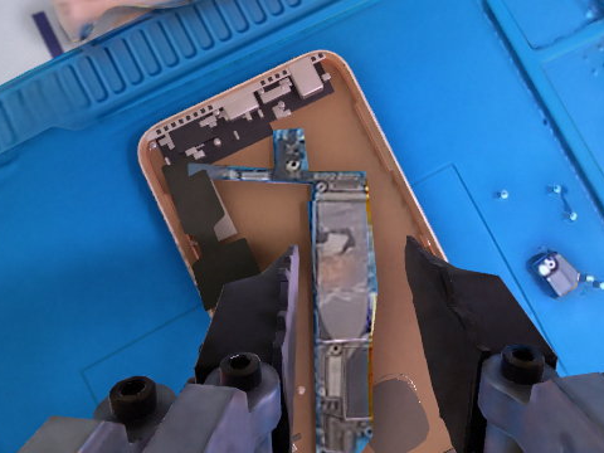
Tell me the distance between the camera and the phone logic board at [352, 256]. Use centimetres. 16.4
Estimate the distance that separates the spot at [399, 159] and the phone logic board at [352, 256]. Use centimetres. 3.7
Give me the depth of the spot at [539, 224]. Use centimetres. 17.0
